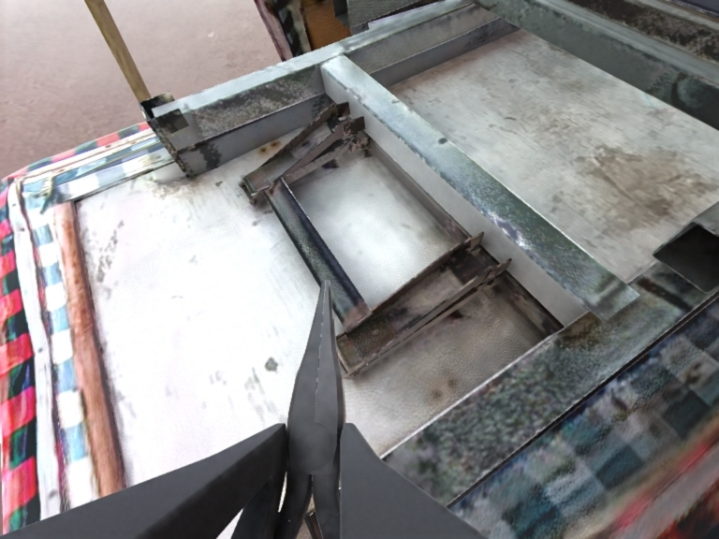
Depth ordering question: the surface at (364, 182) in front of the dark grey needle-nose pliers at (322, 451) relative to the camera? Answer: No.
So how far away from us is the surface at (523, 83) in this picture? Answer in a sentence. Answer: The camera's distance to the surface at (523, 83) comes out to 0.380 meters.
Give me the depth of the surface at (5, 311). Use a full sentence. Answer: The surface at (5, 311) lies at roughly 0.274 meters from the camera.
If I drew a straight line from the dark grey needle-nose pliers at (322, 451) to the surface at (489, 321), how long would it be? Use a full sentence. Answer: A straight line from the dark grey needle-nose pliers at (322, 451) to the surface at (489, 321) would be 0.183 meters long.
